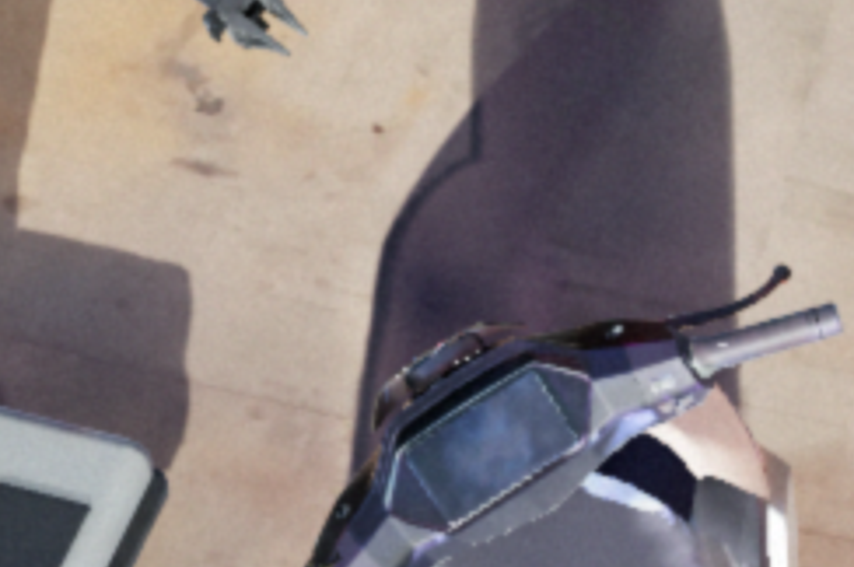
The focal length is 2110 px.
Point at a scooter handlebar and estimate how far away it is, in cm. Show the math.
Location: (533, 397)
Endpoints: (444, 376), (536, 517)
Size in pixels = √((536 − 444)² + (517 − 376)²) = 168 px
Real size ≈ 17.7 cm
Distance = focal length × real size / size in pixels = 2110 × 17.7 / 168 = 222.3 cm
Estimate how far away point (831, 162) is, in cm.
375.9
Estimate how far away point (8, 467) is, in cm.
300.0
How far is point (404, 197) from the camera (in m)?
3.637
